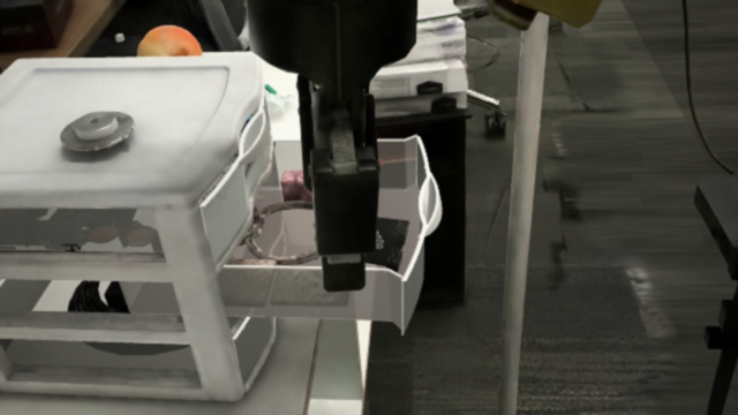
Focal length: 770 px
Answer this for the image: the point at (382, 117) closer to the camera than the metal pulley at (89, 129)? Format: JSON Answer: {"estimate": false}
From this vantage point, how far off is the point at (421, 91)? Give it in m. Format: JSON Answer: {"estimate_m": 1.43}
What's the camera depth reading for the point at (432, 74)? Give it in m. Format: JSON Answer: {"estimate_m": 1.41}
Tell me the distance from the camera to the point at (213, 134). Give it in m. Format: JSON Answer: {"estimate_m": 0.47}
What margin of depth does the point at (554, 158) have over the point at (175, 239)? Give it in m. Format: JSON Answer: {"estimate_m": 1.82}
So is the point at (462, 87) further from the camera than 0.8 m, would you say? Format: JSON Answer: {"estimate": true}
